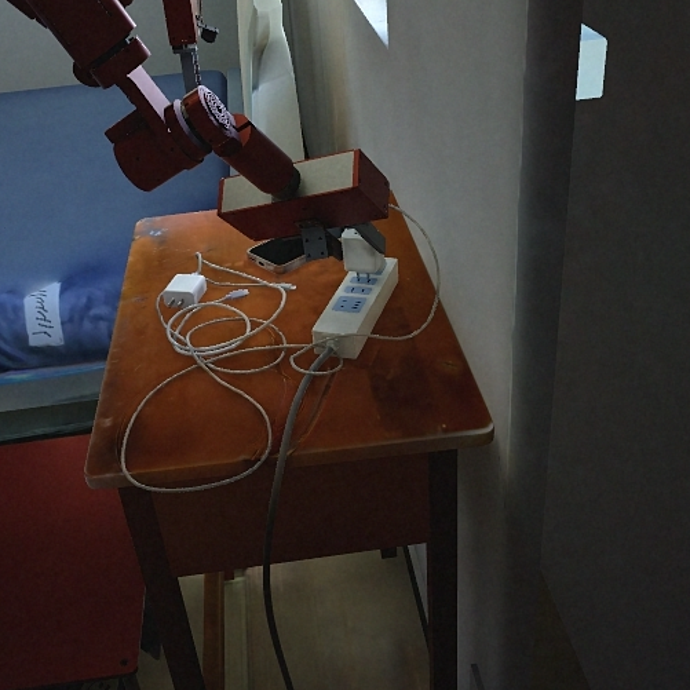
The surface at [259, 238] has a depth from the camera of 36.8 inches.
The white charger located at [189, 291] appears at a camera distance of 41.4 inches.
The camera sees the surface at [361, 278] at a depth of 40.6 inches.
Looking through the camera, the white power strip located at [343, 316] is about 37.9 inches away.
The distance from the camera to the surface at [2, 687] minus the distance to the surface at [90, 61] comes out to 20.3 inches.
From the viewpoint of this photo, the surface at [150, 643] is 55.5 inches away.
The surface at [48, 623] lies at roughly 50.8 inches from the camera.
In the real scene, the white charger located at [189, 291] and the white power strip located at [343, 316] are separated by 8.4 inches, point to point.
